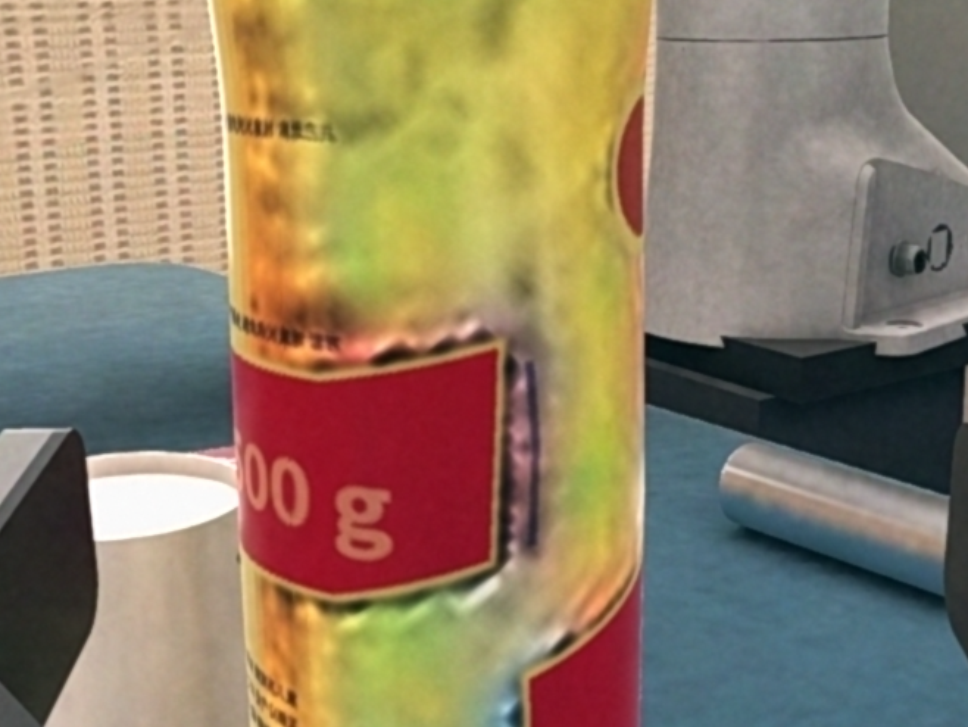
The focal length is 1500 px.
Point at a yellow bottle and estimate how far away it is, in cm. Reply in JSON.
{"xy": [406, 94], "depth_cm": 18.2}
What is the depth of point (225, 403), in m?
0.671
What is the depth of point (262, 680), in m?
0.213
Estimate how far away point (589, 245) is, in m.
0.193
